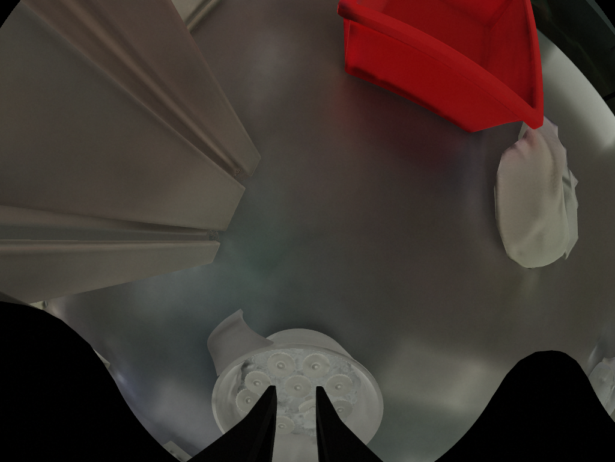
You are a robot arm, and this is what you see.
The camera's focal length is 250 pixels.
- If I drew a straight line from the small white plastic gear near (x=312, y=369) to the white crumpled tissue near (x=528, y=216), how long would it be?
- About 17.1 centimeters.
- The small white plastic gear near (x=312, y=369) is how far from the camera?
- About 12.8 centimeters.
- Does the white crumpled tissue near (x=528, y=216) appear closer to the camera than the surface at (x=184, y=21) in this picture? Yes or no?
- Yes.
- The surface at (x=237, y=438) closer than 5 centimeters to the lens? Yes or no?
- No.
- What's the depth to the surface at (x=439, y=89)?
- About 13.0 centimeters.
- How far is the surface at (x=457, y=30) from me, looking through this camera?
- About 16.8 centimeters.
